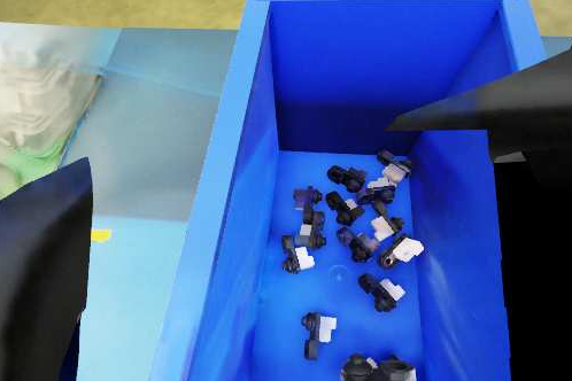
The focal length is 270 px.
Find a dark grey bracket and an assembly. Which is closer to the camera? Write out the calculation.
Dark grey bracket: pixel (392, 376), depth ≈ 16.4 cm
Assembly: pixel (375, 191), depth ≈ 31.8 cm
Compare the depths: 16.4 < 31.8
Answer: dark grey bracket
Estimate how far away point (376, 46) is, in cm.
22.7
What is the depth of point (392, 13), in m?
0.203
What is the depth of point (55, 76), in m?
0.426
